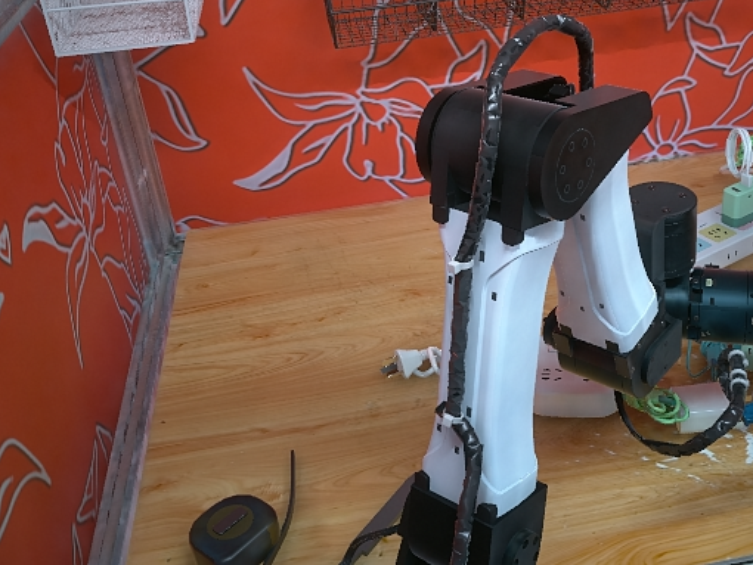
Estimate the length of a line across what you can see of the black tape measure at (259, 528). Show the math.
True size ≈ 6.2 cm
Edges: (236, 495), (277, 554)
Size in the image = √((277 − 236)² + (554 − 495)²) = 72 px
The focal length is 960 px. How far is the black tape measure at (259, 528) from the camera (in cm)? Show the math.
Distance from the camera = focal length × true size / size in the image = 960 × 6.2 / 72 = 82.7 cm
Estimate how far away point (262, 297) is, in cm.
115.1
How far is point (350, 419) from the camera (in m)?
0.94
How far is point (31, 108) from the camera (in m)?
0.91
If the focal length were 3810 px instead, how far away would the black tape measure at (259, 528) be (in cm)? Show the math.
Distance from the camera = focal length × true size / size in the image = 3810 × 6.2 / 72 = 328.1 cm
